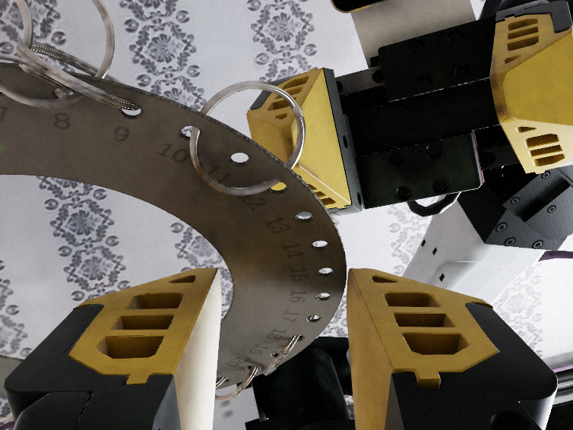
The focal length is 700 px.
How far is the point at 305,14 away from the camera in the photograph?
2.558 ft

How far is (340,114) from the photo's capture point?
0.299 m

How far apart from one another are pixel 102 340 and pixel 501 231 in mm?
333

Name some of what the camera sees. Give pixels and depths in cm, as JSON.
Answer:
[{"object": "grey ring", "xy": [156, 155], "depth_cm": 13.1}]

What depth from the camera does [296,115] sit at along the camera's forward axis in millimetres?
133

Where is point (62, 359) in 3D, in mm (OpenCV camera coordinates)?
(-36, 23, 112)

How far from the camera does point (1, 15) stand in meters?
0.726

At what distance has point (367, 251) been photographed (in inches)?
35.11

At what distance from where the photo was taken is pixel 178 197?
0.463 ft

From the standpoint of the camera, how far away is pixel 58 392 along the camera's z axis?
0.101m

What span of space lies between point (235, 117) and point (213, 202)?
67.3 cm

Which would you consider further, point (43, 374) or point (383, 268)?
point (383, 268)

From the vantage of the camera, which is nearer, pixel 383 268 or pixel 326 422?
pixel 326 422

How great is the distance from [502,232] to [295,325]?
26.3 cm

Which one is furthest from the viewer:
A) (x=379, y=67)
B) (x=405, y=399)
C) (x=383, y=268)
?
(x=383, y=268)

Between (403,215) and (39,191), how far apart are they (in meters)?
0.439

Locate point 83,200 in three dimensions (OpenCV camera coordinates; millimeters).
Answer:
(-234, -16, 806)

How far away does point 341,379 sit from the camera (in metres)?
0.598
